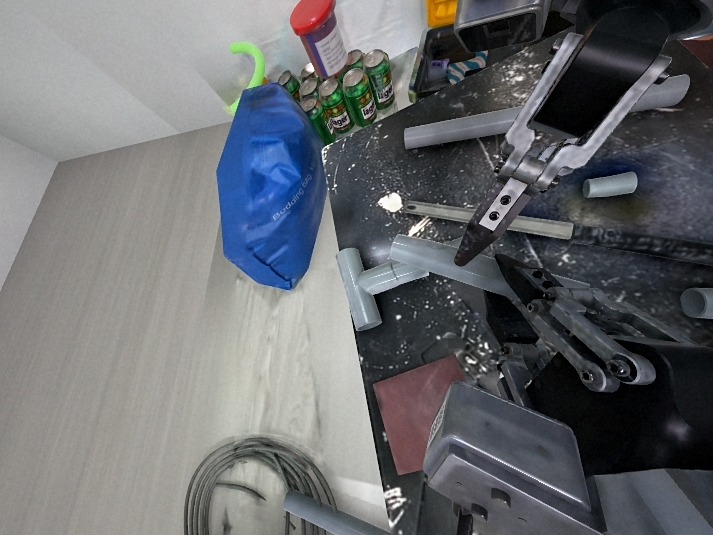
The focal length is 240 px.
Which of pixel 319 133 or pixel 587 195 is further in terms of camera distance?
pixel 319 133

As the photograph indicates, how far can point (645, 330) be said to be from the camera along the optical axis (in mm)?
103

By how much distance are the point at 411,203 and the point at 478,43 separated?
0.184m

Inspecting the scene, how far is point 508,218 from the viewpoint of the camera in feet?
0.457

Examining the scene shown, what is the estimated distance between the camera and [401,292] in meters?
0.309

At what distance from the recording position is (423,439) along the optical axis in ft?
0.829

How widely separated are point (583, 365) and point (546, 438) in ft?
0.125

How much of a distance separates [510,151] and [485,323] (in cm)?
19.5

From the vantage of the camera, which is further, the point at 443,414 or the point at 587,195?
the point at 587,195

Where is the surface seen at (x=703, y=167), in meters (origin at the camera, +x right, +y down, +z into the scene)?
(0.347, -0.100, 0.245)

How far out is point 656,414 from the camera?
0.259 feet

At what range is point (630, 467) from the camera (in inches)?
3.10

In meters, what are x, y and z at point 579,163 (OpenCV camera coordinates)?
(0.101, -0.047, 0.110)

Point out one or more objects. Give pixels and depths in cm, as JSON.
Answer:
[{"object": "blue bag", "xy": [263, 217], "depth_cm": 49.4}, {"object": "small gray pipe stub", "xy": [600, 186], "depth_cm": 25.6}, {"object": "green can", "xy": [307, 103], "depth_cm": 61.4}, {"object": "gray cable coil", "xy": [304, 475], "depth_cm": 48.5}]

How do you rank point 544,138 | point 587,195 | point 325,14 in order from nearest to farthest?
1. point 587,195
2. point 544,138
3. point 325,14

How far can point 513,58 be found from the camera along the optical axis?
35.6cm

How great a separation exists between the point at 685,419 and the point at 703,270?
0.872 feet

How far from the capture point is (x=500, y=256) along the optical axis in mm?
185
